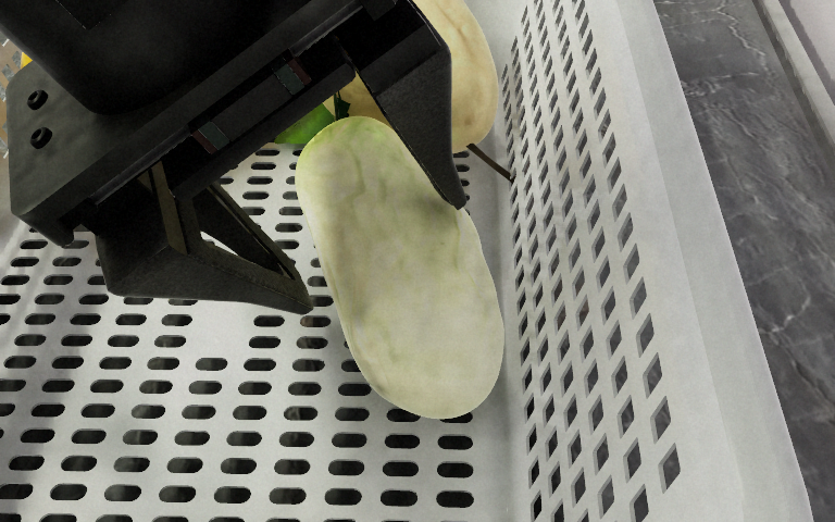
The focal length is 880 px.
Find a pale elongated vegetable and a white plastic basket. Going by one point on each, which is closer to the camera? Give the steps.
Pale elongated vegetable: at (400, 310), depth ≈ 24.6 cm
White plastic basket: at (712, 380), depth ≈ 15.1 cm
Compare the depths: 15.1 < 24.6
Closer to the camera: white plastic basket
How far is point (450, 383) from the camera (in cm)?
23.5
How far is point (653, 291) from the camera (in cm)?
17.8
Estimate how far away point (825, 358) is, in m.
0.289
